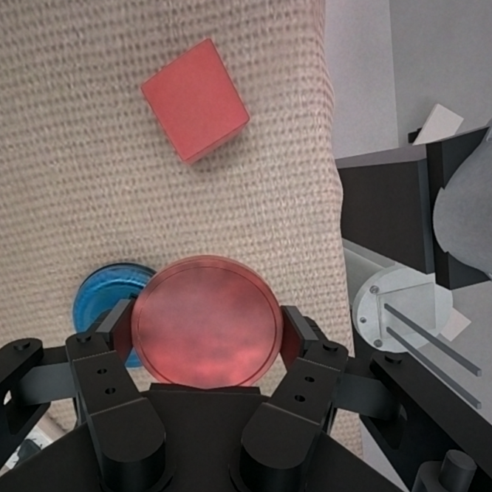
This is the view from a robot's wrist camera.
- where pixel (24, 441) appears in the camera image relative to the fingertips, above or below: below
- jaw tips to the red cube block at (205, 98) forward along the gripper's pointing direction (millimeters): 165
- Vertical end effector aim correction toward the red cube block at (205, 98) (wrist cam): up
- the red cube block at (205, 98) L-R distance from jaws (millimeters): 4 to the left
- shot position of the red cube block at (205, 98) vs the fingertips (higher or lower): higher
